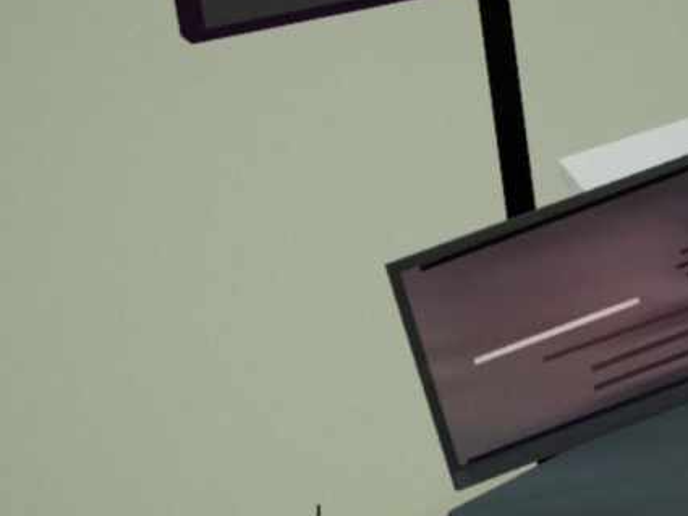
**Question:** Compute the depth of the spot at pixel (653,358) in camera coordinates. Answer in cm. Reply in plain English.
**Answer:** Roughly 393 cm from the viewpoint.

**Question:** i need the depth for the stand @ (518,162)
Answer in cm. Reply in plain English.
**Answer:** Maybe 385 cm.

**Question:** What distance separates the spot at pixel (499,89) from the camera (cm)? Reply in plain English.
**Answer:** It's about 381 cm away.

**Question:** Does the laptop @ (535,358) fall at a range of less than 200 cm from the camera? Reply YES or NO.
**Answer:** NO.

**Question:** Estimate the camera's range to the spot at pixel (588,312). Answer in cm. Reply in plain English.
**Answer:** It's roughly 389 cm from the lens.

